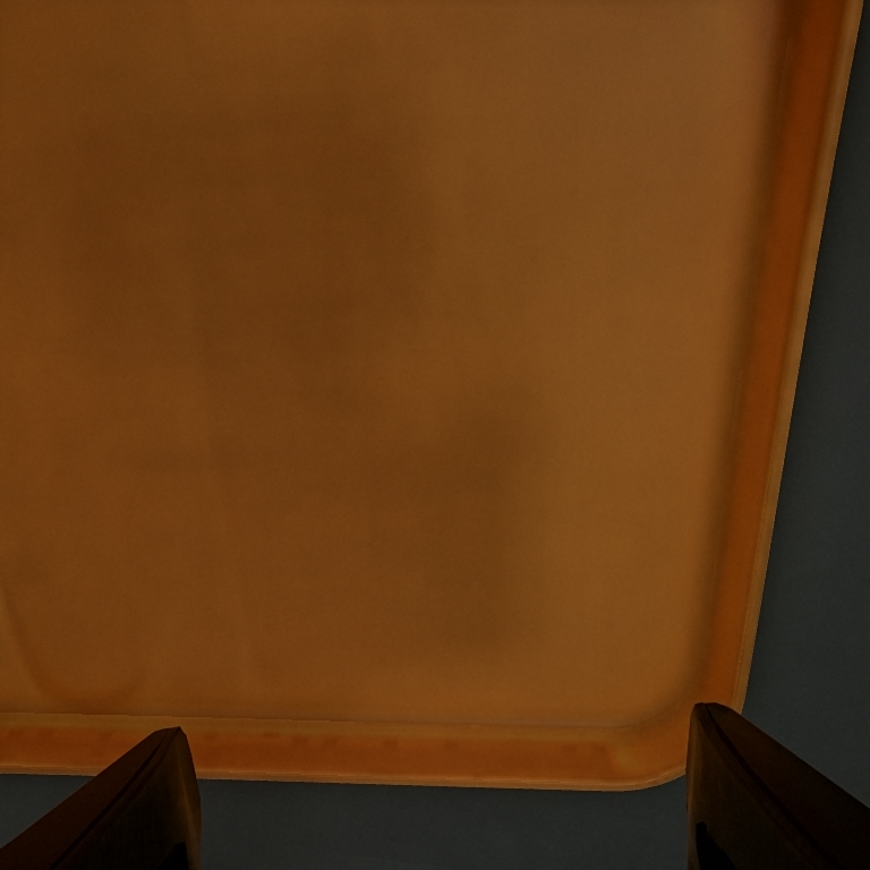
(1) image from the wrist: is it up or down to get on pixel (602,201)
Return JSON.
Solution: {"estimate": "up"}
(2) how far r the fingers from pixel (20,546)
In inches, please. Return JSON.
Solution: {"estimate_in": 6.2}
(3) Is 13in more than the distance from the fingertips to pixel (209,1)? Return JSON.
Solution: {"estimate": true}
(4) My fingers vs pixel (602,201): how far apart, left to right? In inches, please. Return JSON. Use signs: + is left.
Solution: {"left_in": -1.4}
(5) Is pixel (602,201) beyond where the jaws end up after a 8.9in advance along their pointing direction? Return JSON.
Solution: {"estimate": false}
